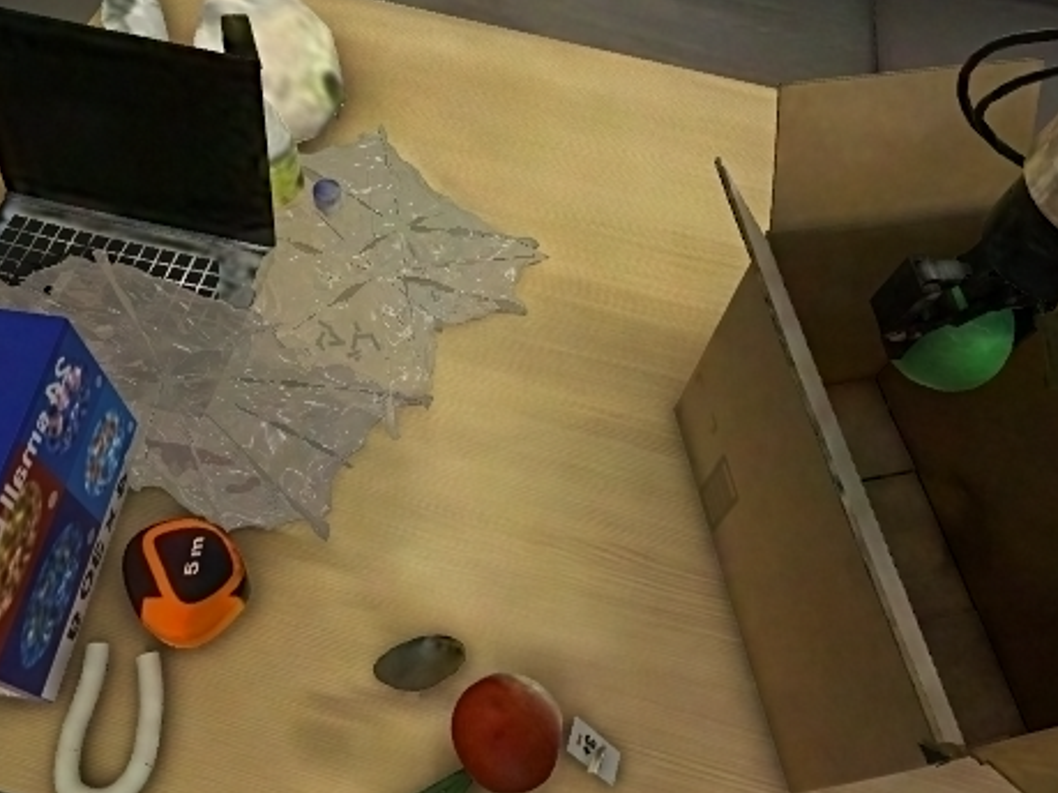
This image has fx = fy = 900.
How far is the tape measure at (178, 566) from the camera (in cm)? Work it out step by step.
Actual size ~ 10.1 cm
Endpoints: (157, 523), (214, 636)
Size in pixels = sqrt((214 - 157)**2 + (636 - 523)**2) = 127 px
Distance from the camera = focal length * actual size / size in pixels = 900 * 10.1 / 127 = 71.6 cm
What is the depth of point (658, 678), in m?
0.716
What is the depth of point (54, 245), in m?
0.879
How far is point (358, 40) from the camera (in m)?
1.076
